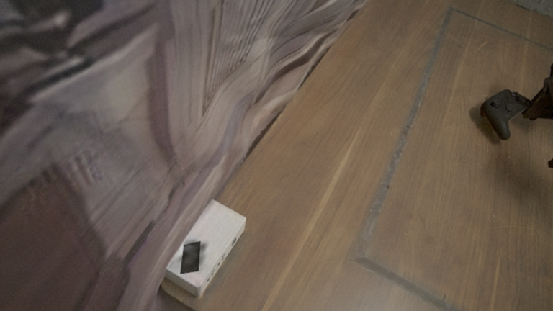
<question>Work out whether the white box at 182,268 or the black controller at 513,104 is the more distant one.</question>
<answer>black controller</answer>
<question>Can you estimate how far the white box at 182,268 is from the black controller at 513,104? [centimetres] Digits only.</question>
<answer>84.3</answer>
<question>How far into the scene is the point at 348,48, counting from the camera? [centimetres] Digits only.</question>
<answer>107.6</answer>
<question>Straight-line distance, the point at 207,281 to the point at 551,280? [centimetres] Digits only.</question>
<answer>64.4</answer>
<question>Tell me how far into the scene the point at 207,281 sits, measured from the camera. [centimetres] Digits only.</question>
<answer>59.4</answer>
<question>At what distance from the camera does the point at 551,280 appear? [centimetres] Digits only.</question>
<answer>73.4</answer>
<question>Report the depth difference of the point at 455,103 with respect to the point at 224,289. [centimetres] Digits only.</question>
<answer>39.1</answer>
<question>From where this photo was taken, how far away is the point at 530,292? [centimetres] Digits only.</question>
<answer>71.0</answer>
